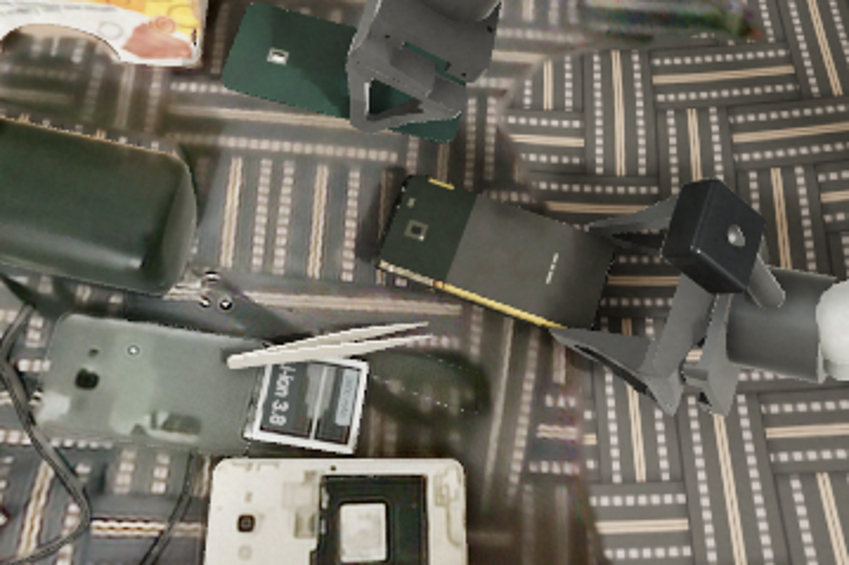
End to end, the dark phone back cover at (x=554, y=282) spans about 13.6 centimeters.
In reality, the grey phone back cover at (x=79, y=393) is 6.9 centimeters wide.
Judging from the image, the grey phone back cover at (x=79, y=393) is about 12.2 centimeters long.
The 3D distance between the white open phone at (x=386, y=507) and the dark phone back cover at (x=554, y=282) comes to 16.5 centimeters.
